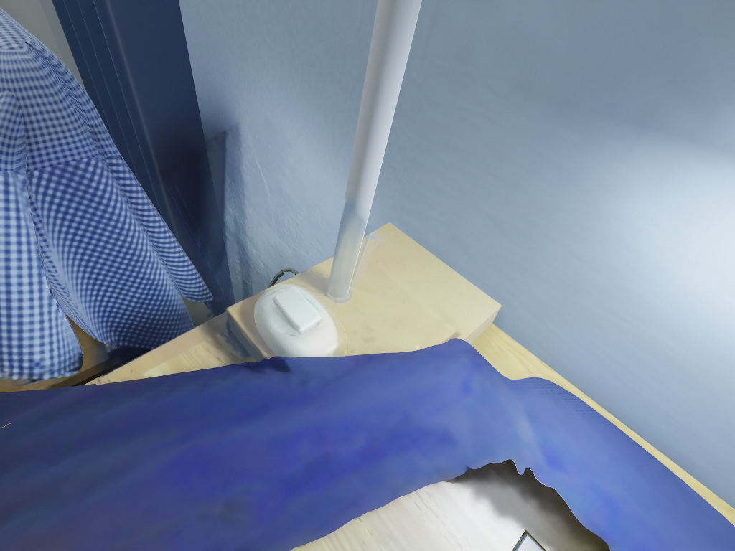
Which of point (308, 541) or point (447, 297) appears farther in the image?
point (447, 297)

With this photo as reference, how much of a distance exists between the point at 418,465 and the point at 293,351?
0.354 feet

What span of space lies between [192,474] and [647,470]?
0.938ft

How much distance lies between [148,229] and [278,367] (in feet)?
1.290

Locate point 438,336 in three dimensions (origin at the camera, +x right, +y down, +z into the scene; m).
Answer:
(0.054, 0.047, 0.307)

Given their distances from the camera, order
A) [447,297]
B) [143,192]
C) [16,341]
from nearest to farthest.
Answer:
1. [447,297]
2. [16,341]
3. [143,192]

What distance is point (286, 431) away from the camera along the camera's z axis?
0.240m

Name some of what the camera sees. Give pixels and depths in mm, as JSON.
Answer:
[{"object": "light wooden slab", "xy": [375, 270], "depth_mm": 349}, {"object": "white rocker switch", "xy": [296, 305], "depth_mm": 277}]

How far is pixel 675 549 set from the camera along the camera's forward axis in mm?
236

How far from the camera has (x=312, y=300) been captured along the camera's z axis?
29.3 cm

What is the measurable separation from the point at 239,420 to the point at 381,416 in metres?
0.086

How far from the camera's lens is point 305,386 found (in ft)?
0.852

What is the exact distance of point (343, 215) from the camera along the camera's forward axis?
254mm

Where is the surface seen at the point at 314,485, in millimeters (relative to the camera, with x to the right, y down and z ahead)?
(-31, 123, 238)

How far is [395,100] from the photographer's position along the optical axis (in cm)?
19.1

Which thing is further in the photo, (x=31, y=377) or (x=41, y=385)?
(x=41, y=385)

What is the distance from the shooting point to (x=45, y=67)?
388 millimetres

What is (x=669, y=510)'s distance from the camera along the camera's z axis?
0.252 m
